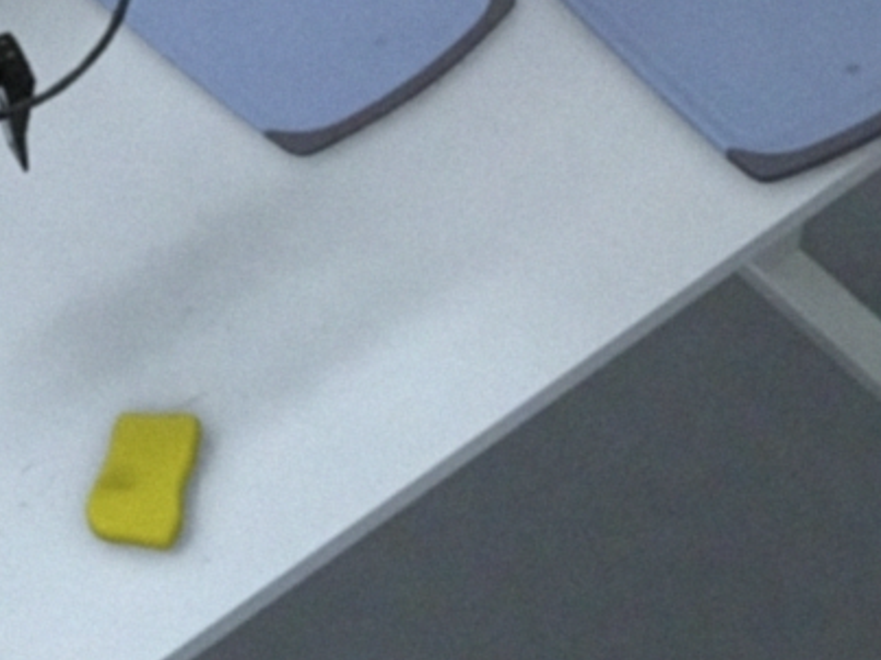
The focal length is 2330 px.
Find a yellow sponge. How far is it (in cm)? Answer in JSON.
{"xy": [149, 492], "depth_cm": 151.7}
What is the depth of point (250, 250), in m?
1.65
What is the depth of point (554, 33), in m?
1.75
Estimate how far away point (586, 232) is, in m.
1.64
